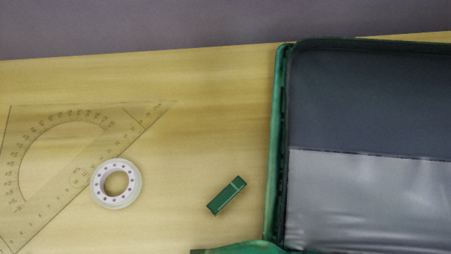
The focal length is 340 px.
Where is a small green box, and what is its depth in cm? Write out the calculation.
Position in the image: (233, 186)
Edge pixels: (210, 211), (243, 179)
Size in the image = sqrt((243 - 210)**2 + (211 - 179)**2) = 46 px
Actual size ~ 3.9 cm
Depth = focal length * actual size / size in the image = 340 * 3.9 / 46 = 28.8 cm
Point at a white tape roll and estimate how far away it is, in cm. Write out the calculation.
Position in the image: (132, 191)
Edge pixels: (97, 202), (134, 165)
Size in the image = sqrt((134 - 97)**2 + (202 - 165)**2) = 52 px
Actual size ~ 4.4 cm
Depth = focal length * actual size / size in the image = 340 * 4.4 / 52 = 28.8 cm
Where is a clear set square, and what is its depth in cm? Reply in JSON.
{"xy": [120, 120], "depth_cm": 33.1}
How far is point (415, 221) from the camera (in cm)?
26.4
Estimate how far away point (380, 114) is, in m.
0.28
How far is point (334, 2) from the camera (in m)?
0.30
